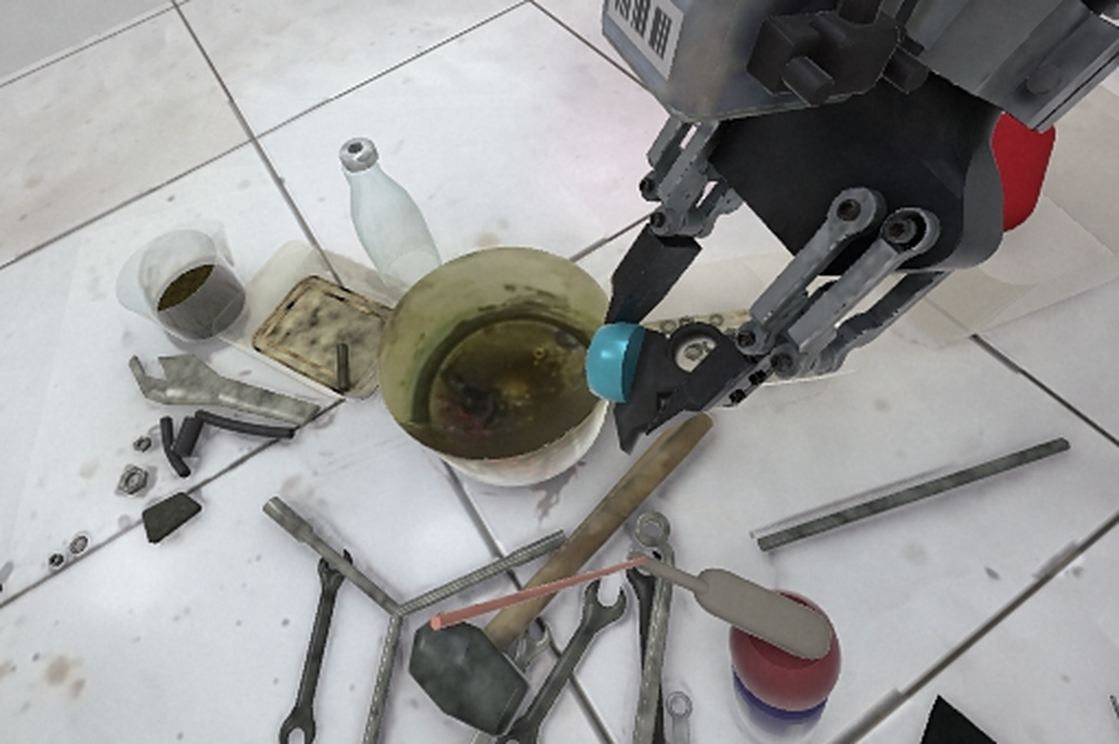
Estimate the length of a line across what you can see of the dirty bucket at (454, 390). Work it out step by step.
Actual span ≈ 17.1 cm
Edges: (490, 483), (495, 247)
Span in the image = sqrt((495 - 490)^2 + (483 - 247)^2) = 236 px
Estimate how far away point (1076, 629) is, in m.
0.327
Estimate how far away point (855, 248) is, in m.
0.138
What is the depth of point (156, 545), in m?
0.430
